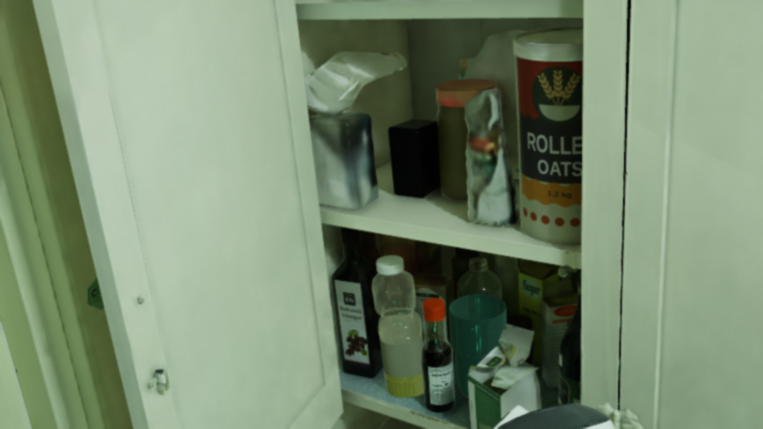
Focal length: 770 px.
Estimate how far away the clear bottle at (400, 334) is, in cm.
116.4
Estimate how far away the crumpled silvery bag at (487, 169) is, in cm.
97.7
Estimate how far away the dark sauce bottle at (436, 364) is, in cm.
112.9
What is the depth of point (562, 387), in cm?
100.9
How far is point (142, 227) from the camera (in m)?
0.750
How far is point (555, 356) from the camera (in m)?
1.150
